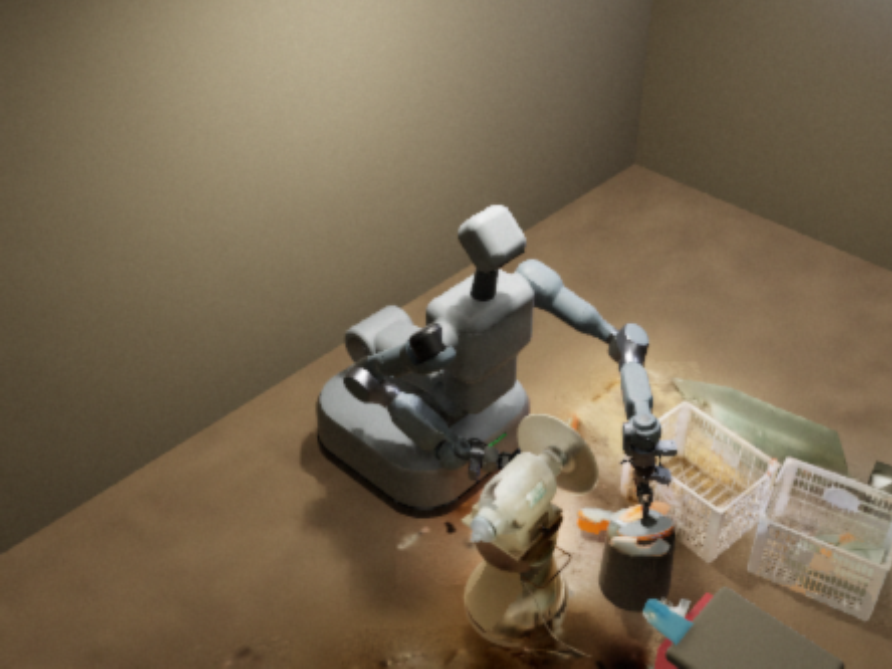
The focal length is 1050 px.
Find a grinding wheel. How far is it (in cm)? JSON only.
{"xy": [575, 479], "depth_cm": 292.5}
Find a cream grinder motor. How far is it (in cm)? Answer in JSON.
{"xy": [521, 501], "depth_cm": 272.9}
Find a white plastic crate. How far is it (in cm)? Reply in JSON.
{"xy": [714, 533], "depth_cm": 314.3}
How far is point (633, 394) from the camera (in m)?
2.887
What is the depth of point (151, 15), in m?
2.829
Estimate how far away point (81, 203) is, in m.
2.900
